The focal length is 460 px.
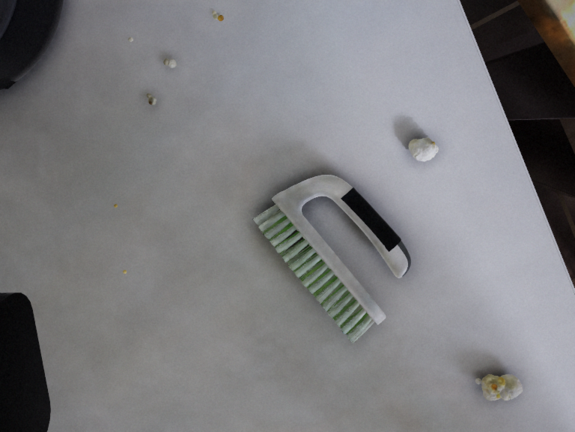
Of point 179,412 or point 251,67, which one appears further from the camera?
point 179,412

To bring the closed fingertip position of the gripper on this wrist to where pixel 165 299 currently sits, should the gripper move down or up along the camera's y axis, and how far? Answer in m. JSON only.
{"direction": "down", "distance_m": 0.044}

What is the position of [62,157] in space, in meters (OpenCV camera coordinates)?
(-0.152, -0.039, 0.314)

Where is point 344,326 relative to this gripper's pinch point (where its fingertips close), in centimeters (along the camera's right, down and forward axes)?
(2.6, 5.3, 21.4)

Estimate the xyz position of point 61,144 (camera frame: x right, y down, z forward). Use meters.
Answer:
(-0.152, -0.048, 0.312)

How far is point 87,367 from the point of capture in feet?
1.124

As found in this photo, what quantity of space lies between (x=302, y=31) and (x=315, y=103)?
0.046 metres

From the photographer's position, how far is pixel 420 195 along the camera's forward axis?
0.314 metres

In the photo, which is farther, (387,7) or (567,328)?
(567,328)

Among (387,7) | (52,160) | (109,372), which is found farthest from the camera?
(109,372)

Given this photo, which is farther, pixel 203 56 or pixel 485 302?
pixel 485 302

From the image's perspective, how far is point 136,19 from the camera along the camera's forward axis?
0.296 metres

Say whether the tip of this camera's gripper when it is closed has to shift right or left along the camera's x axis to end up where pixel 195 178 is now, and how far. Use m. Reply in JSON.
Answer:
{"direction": "left", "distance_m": 0.072}

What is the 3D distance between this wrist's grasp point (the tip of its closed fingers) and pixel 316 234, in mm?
214

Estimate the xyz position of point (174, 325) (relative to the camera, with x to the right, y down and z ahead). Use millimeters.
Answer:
(-82, 79, 335)

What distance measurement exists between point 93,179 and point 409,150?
214mm

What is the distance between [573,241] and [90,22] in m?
1.128

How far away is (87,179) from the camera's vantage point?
1.037ft

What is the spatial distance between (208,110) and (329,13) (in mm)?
99

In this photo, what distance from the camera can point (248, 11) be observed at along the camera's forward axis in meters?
0.294

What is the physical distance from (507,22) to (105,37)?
0.959 meters

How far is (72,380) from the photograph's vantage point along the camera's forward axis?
34.5 cm

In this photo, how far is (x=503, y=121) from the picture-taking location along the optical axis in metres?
0.303

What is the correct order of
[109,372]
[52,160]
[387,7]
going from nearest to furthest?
[387,7] < [52,160] < [109,372]

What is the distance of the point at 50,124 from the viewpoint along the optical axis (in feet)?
1.016

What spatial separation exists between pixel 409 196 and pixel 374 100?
6.8 centimetres

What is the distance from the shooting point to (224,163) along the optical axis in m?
0.312
